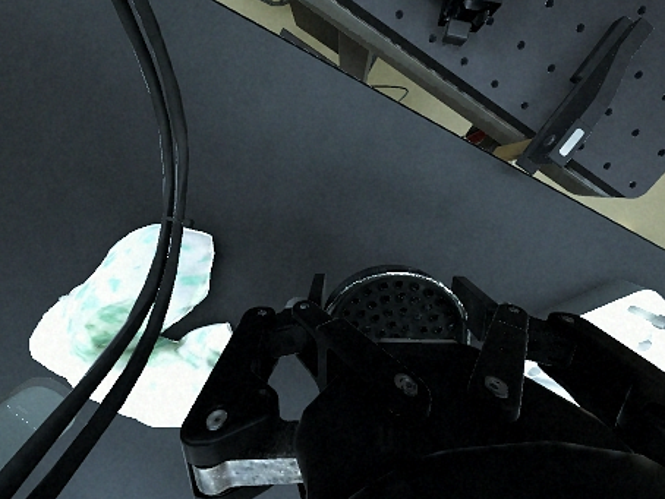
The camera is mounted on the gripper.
**Question:** Estimate the real-world distance between the spot at column 648, row 41 and the spot at column 519, row 217. Use metres.
**Answer:** approximately 0.148 m

**Question:** the camera and the spot at column 327, row 149 more than 0.1 m apart? Return a boolean.
**Answer:** true

**Question:** I'm checking: the spot at column 648, row 41 further than 0.09 m from the camera? Return a boolean.
**Answer:** true

**Question:** Is it the case that the spot at column 664, row 281 is closer to the camera than the spot at column 116, row 469? Return a boolean.
**Answer:** true

